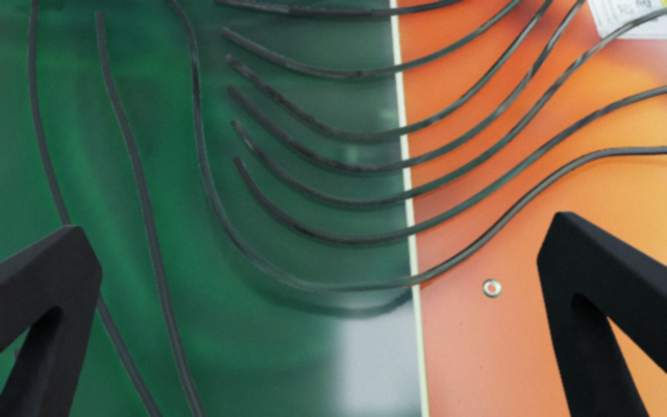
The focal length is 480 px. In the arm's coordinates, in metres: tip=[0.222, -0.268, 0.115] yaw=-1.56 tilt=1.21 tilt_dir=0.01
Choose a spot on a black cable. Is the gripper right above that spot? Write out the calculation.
Black cable: pixel (661, 149)
Where the gripper would land: (324, 340)
Gap right in the picture: about 0.143 m
Gap up in the picture: about 0.078 m
Picture right, in the arm's axes = (cos(yaw), sin(yaw)) = (cos(-1.56), sin(-1.56)) = (0.011, -1.000)
Picture up, in the arm's axes = (-sin(yaw), cos(yaw)) = (1.000, 0.011)
Move = gap right * picture right + gap up * picture up = 0.143 * (0.011, -1.000) + 0.078 * (1.000, 0.011) = (0.080, -0.142) m
Goal = tip + move = (0.222, -0.268) + (0.080, -0.142) = (0.302, -0.410) m
Distance to move = sqrt(0.080^2 + (-0.142)^2) = 0.163 m
Lined up (within 0.02 m)? 0.163 >= 0.02, so no
